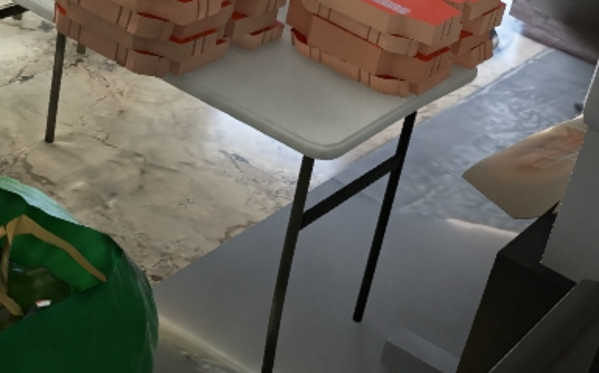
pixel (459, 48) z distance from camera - 2.72 metres
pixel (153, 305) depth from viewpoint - 2.78 metres
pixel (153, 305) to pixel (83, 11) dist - 0.67 metres
